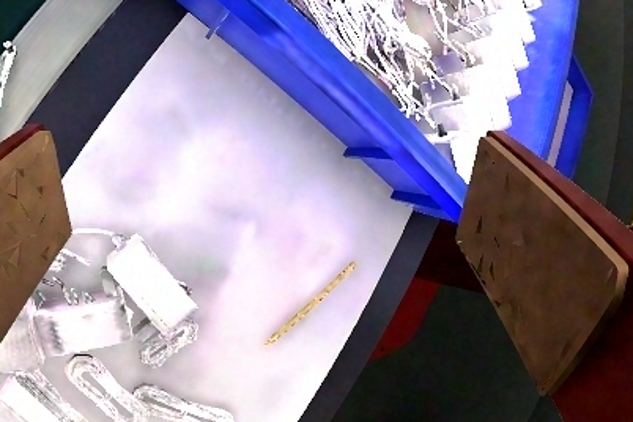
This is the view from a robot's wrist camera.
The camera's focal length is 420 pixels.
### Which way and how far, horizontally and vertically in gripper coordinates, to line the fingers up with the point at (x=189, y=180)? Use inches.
1.9 inches left / 3.4 inches down

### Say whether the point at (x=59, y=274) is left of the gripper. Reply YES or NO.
YES

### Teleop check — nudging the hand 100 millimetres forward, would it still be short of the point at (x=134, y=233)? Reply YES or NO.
YES

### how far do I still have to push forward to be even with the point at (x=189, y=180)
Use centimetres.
approximately 16.8 centimetres

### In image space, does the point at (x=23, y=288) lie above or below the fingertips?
below

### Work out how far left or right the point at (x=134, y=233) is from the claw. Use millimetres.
82 millimetres left

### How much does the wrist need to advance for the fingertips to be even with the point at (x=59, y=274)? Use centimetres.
approximately 11.1 centimetres

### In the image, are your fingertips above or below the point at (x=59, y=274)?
above

